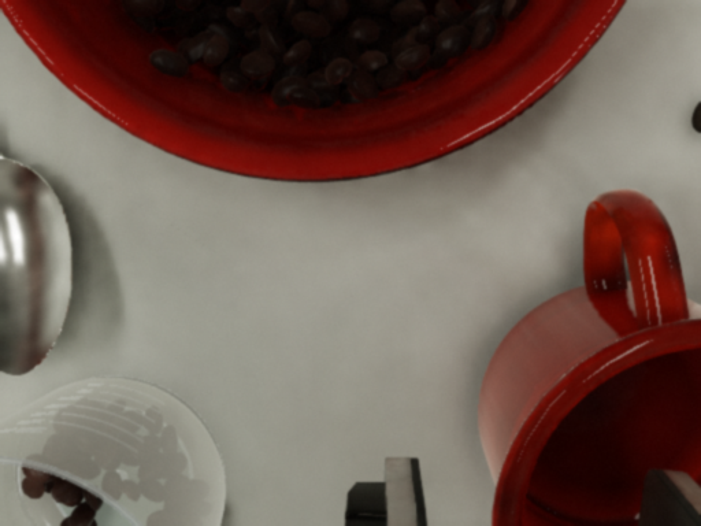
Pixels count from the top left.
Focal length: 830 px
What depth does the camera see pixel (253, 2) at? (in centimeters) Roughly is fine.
20
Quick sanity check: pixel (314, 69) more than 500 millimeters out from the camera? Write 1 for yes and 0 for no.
0
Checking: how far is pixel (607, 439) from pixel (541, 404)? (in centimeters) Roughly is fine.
9
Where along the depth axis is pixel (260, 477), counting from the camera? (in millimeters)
260
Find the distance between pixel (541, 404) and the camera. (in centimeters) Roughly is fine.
17
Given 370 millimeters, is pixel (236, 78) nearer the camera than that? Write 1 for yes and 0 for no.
1
